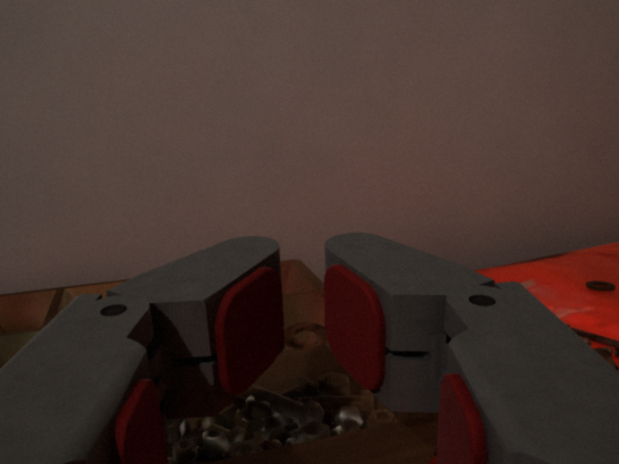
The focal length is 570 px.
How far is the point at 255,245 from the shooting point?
0.172 meters

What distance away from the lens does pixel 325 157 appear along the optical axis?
436mm

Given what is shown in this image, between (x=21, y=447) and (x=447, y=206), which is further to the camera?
(x=447, y=206)

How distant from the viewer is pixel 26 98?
1.182ft

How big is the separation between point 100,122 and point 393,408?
0.303 meters

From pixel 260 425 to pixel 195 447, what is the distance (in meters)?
0.032

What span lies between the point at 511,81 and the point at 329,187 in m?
0.181

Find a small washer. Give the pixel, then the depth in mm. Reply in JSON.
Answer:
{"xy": [289, 333], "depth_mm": 187}

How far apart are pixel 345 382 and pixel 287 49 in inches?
10.40

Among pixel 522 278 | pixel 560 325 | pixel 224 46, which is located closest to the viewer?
pixel 560 325

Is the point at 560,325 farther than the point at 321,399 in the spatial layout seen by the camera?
No

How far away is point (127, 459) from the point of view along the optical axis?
0.098m

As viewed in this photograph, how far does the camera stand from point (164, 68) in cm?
38.4

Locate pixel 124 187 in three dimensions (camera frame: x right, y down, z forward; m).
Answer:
(-0.126, -0.031, 0.391)

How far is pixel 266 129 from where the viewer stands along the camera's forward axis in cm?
41.6

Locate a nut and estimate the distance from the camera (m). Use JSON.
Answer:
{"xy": [217, 436], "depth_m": 0.190}

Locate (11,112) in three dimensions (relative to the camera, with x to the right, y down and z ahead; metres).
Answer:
(-0.187, -0.075, 0.359)

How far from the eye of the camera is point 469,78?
46.5 cm

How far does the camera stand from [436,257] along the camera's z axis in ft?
0.520
